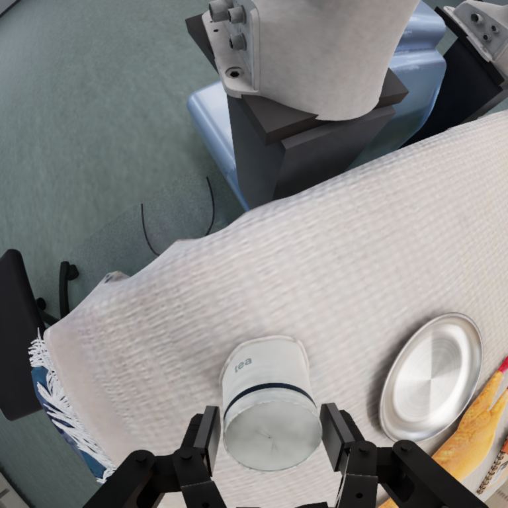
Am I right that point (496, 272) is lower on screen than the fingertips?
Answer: Nope.
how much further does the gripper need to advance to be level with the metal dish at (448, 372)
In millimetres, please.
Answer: 62 mm.
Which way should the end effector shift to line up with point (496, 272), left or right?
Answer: Right.
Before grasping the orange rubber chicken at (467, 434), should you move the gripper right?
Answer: Yep.
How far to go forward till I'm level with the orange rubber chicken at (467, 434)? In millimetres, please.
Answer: 26 mm.
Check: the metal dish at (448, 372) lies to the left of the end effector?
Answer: Nope.
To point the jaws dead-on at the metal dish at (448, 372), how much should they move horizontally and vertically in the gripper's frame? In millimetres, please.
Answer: Right: 190 mm and down: 29 mm.
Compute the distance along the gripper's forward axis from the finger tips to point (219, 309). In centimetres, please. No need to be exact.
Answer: 7 cm.
